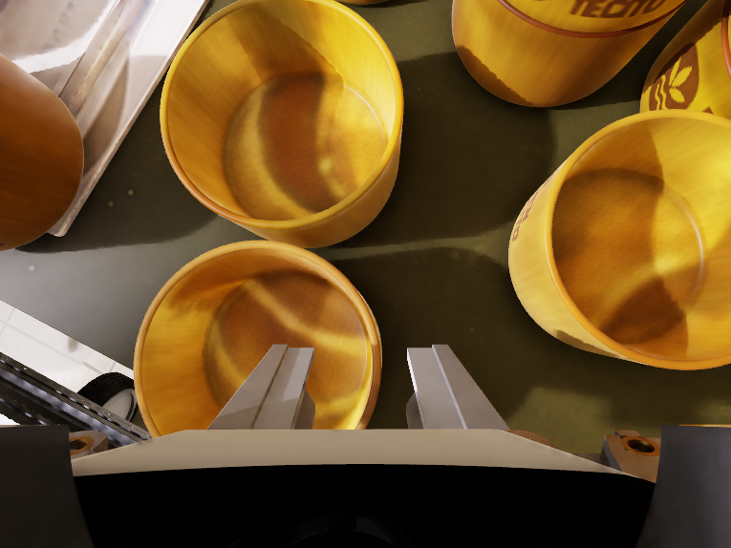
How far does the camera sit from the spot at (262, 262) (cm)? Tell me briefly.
18.4 centimetres from the camera.
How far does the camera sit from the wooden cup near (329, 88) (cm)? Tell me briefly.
21.4 centimetres from the camera.
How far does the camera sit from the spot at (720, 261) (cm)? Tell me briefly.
18.7 centimetres from the camera.
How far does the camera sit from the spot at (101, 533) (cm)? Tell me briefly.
2.4 centimetres from the camera.
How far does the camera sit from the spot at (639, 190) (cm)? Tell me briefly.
20.1 centimetres from the camera.
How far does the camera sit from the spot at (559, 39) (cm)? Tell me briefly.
16.4 centimetres from the camera.
